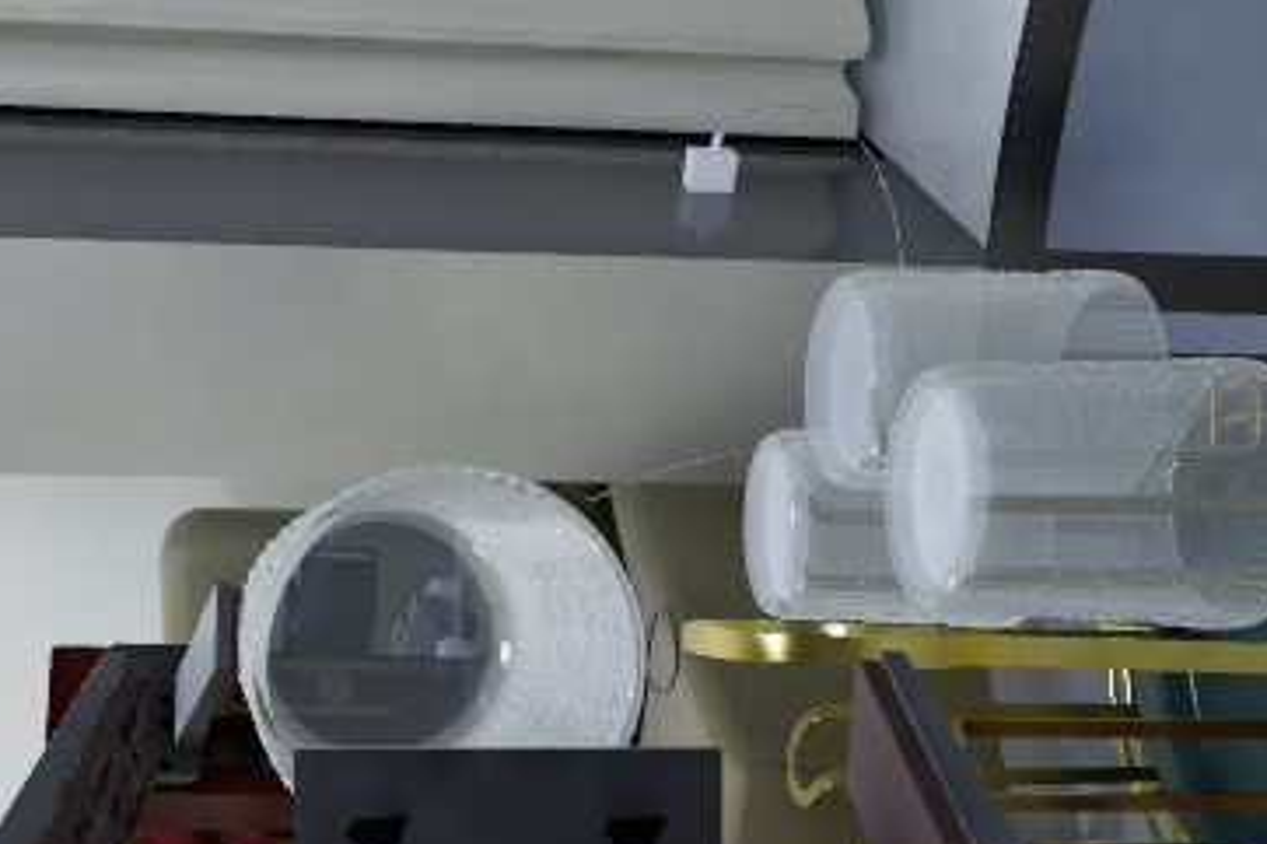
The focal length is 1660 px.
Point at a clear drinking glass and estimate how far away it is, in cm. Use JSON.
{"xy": [1037, 460], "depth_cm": 44.0}
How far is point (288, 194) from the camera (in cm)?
188.7
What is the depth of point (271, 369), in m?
1.806
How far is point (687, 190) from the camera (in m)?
2.005
